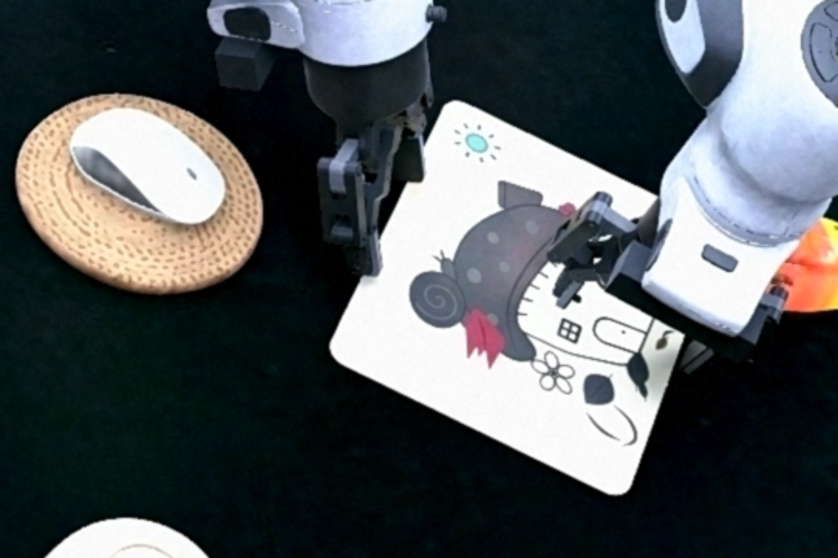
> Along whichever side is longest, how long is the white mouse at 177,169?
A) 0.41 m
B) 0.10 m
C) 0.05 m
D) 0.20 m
B
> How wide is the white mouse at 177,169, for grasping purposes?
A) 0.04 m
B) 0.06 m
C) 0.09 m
B
